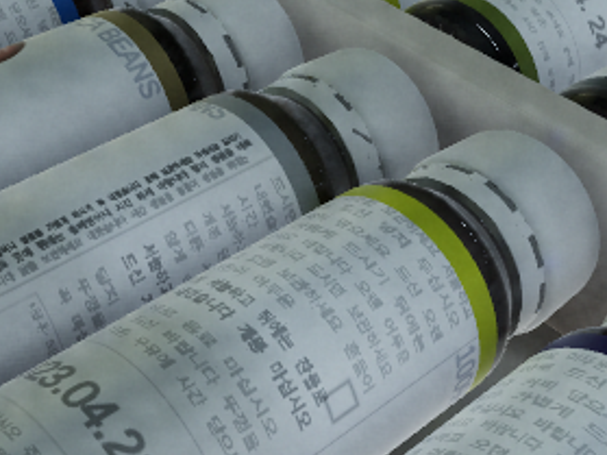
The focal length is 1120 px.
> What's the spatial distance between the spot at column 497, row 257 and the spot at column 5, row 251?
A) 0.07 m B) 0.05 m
B
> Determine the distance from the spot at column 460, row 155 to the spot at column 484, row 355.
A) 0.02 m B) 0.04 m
A
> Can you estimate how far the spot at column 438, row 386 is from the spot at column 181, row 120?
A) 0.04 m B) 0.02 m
A
